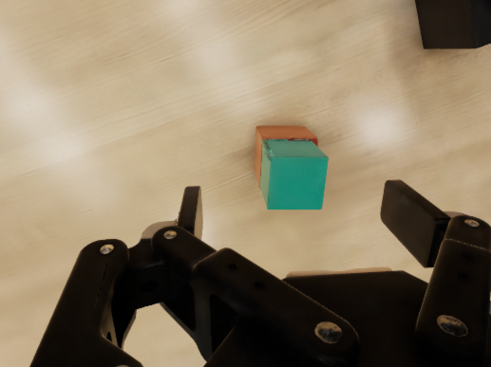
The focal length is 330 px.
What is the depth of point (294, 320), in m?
0.068
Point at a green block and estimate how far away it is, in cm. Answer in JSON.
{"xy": [289, 181], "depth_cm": 25.3}
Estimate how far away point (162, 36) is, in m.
0.306
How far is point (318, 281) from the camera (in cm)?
8.8
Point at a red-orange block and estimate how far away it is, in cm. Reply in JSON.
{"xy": [274, 134], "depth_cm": 30.1}
